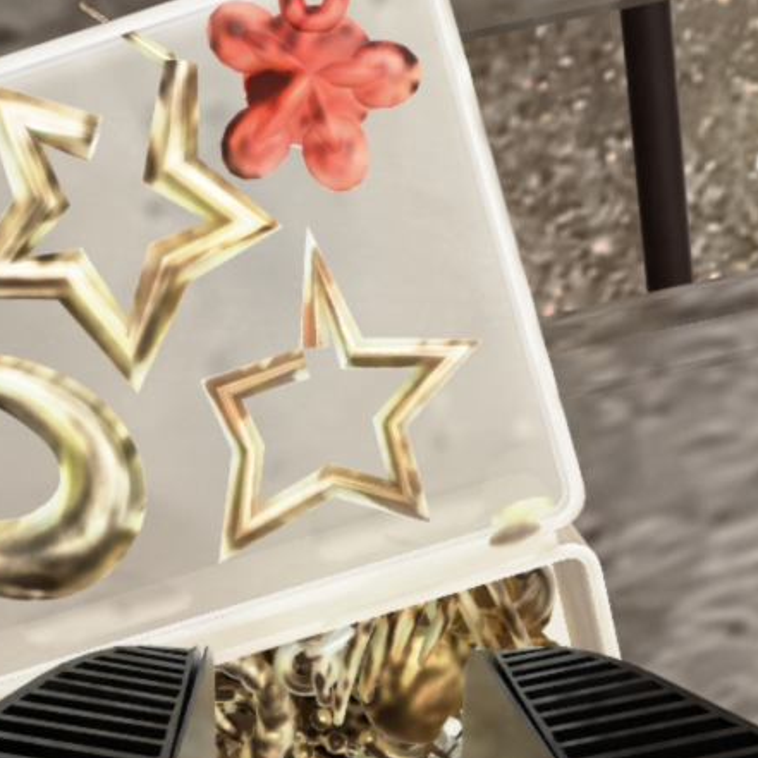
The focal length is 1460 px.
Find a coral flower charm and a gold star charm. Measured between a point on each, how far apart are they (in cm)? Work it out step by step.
Coral flower charm: pixel (313, 95), depth ≈ 16.9 cm
Gold star charm: pixel (392, 432), depth ≈ 17.7 cm
Difference in the image plane ≈ 4.0 cm
Depth difference = 17.7 − 16.9 = 0.8 cm
Straight-line distance = √(difference in the image plane² + depth difference²) = √(4.0² + 0.8²) = 4.1 cm
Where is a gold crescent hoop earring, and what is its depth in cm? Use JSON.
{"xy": [24, 562], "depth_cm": 17.8}
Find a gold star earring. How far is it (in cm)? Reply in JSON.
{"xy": [83, 282], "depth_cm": 17.4}
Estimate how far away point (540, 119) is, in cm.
64.5
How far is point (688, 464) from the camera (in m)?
0.206
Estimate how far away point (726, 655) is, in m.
0.219
